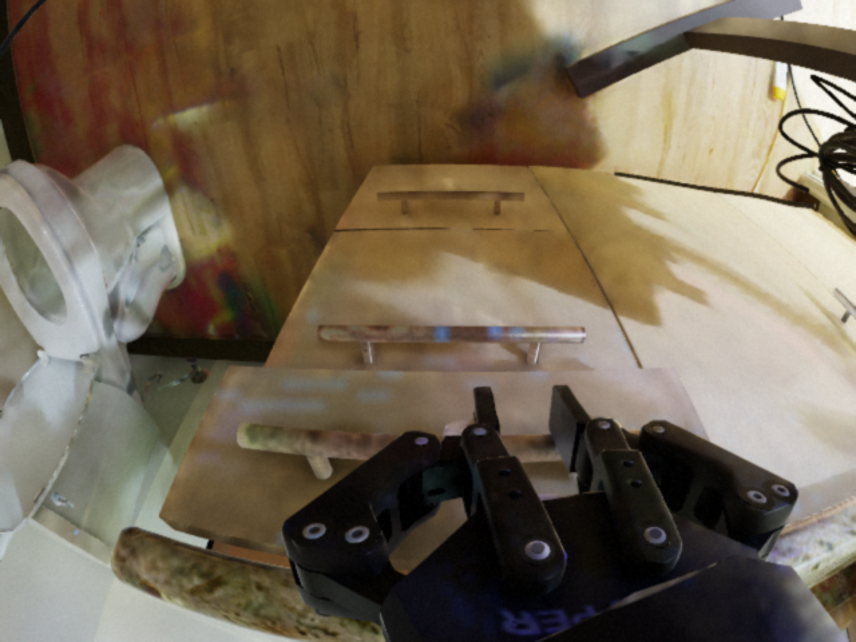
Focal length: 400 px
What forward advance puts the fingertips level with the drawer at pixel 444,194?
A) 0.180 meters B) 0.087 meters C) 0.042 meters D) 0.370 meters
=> D)
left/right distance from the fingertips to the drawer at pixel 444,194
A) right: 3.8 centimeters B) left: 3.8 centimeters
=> B)
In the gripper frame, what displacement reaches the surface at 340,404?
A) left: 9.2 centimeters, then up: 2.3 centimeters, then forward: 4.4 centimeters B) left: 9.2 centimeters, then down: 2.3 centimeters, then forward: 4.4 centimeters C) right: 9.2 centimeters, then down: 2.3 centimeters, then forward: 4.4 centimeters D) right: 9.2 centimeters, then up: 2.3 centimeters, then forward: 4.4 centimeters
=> B)
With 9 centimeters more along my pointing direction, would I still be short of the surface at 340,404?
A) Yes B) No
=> B)
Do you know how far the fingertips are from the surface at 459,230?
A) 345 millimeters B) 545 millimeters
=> A)
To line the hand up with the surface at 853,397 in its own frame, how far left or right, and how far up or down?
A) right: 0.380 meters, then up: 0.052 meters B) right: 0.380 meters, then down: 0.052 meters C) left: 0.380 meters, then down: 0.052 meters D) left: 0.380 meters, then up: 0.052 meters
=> B)
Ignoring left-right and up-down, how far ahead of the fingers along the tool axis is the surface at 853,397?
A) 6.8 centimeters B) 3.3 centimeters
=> A)
